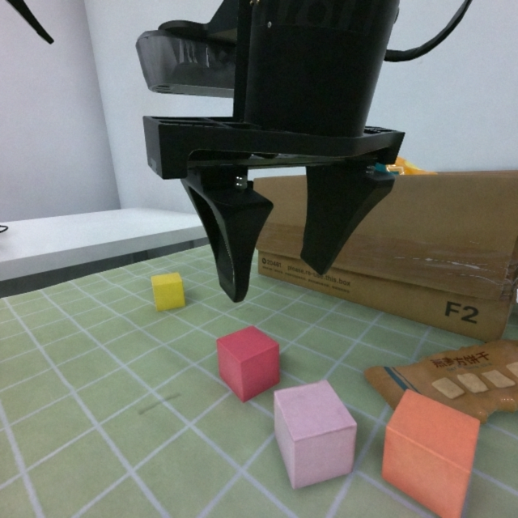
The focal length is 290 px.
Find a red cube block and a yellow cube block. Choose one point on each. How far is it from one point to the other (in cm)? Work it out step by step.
Red cube block: at (252, 369), depth ≈ 20.2 cm
Yellow cube block: at (174, 292), depth ≈ 34.6 cm
Offset in the image plane ≈ 10.5 cm
Depth offset = 34.6 − 20.2 = 14.4 cm
Distance = √(offset in the image plane² + depth offset²) = √(10.5² + 14.4²) = 17.8 cm
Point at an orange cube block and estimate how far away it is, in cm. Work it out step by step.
Pixel: (421, 436)
Opposite edges: (412, 497), (451, 407)
Size in pixels = √((451 − 412)² + (497 − 407)²) = 98 px
Actual size ≈ 4.8 cm
Distance from the camera = focal length × actual size / size in pixels = 290 × 4.8 / 98 = 14.2 cm
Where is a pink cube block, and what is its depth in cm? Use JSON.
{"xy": [305, 431], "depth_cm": 14.1}
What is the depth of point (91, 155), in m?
1.251
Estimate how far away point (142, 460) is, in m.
0.167
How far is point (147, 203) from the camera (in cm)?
116.5
